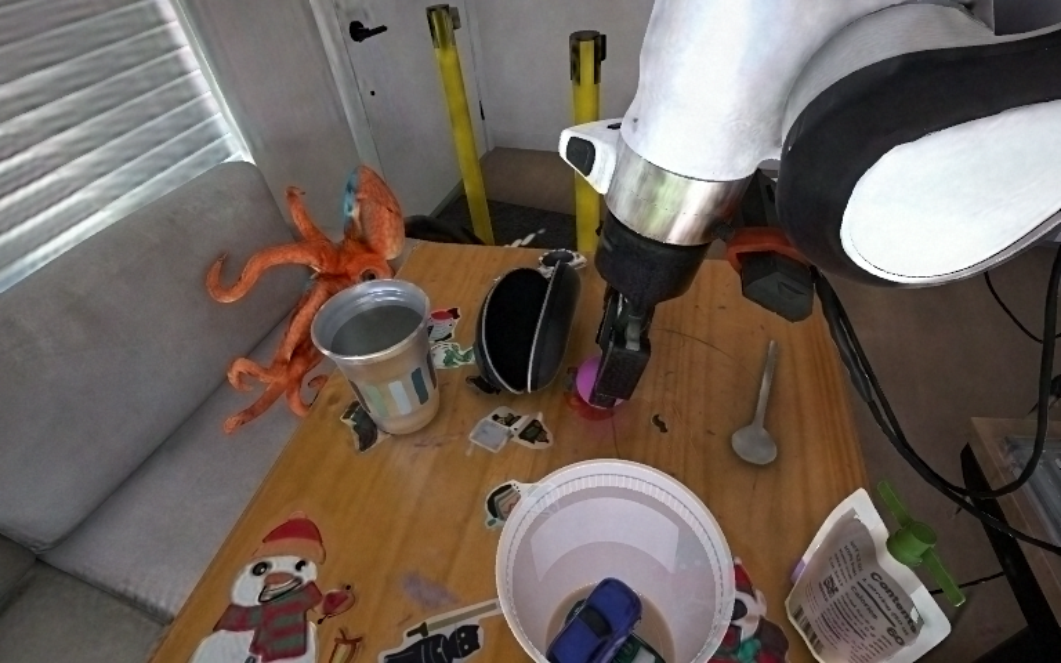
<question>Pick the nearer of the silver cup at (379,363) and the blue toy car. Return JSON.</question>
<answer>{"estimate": "blue toy car"}</answer>
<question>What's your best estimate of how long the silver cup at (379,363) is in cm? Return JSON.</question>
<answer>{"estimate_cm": 13.6}</answer>
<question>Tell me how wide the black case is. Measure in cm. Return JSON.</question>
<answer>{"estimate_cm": 9.4}</answer>
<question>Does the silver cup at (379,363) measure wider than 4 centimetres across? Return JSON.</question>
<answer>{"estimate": true}</answer>
